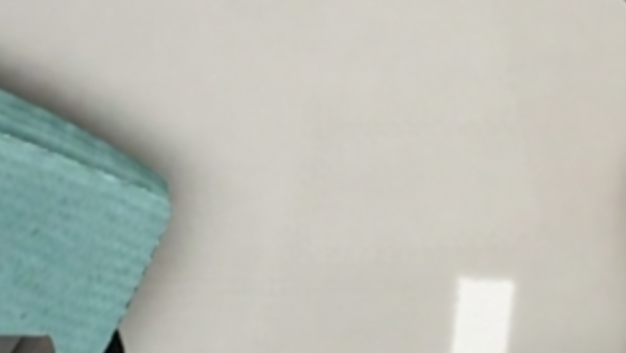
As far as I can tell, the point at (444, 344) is 41.3 cm from the camera.
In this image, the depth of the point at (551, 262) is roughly 39.7 cm.
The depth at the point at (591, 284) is 40.1 cm.
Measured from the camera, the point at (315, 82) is 36.8 cm away.
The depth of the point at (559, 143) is 37.7 cm.
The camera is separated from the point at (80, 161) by 36.7 cm.
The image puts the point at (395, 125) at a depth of 37.5 cm.
